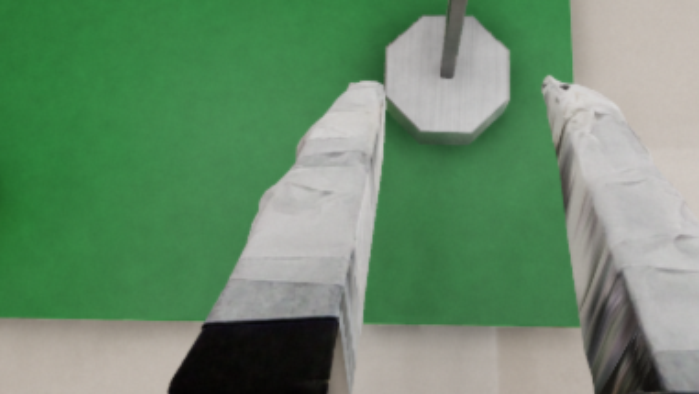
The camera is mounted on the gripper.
### Tell me the distance from the camera to pixel (681, 125).
Its depth is about 20.2cm.

### Can you estimate how far pixel (681, 125) is from pixel (94, 140)?
Close to 20.5cm.

### What's the as-the-crow-flies distance from pixel (586, 372) to pixel (650, 19)?
Close to 12.9cm.

### Give the depth of pixel (650, 19) relative to the camera.
It's about 20.9cm away.

### distance camera pixel (586, 372)
It's roughly 19.4cm from the lens.

